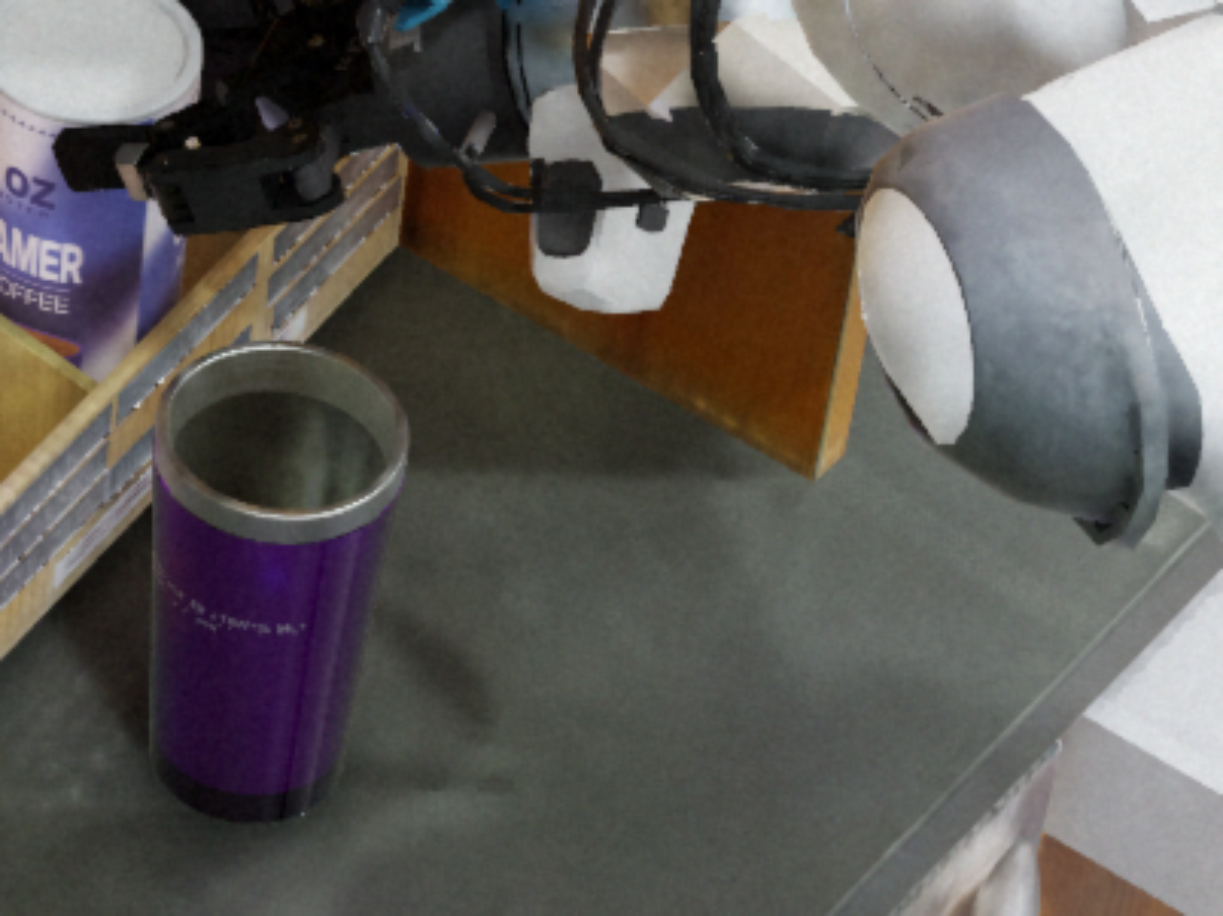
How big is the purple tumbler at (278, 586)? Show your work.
True span ≈ 17.0 cm
Endpoints: (276, 821), (282, 341)
Span in pixels = √((282 - 276)² + (821 - 341)²) = 480 px
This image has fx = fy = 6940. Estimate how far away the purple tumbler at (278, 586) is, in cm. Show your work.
Depth = focal length · true span / span in pixels = 6940 · 17.0 / 480 = 245.8 cm
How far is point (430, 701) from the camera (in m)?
2.394
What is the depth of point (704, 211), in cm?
244.8
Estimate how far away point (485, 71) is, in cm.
224.2
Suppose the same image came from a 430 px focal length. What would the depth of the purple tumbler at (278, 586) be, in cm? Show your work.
Depth = focal length · true span / span in pixels = 430 · 17.0 / 480 = 15.2 cm
